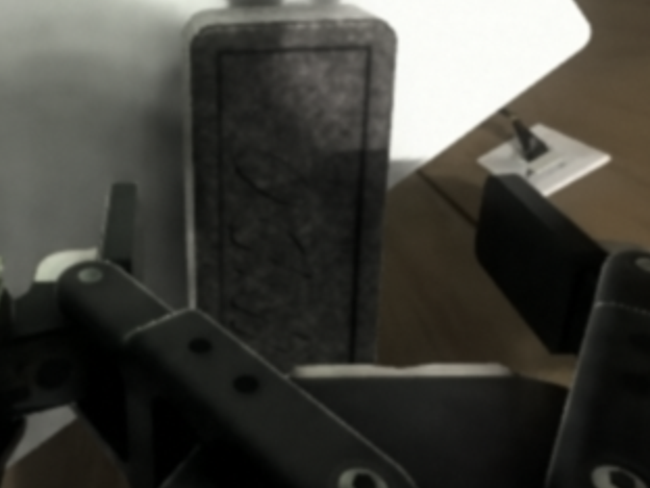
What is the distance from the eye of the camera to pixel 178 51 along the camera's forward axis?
0.188m

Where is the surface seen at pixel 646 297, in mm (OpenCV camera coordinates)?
(45, 7, 123)

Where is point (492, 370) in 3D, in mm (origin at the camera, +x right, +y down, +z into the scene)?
(20, 17, 110)

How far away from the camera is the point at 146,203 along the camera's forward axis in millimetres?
205

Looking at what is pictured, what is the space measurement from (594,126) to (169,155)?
730 mm

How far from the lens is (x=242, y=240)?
187mm

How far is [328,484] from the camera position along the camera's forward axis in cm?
7.7

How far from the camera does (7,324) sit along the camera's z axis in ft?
0.334

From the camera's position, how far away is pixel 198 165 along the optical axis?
17.4 centimetres

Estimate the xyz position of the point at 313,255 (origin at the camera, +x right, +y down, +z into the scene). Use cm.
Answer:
(-0.6, 0.2, 19.3)

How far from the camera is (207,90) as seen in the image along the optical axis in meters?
0.166

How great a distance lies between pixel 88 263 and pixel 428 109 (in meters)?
0.127

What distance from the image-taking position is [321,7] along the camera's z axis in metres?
0.184

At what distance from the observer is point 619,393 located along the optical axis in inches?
3.76
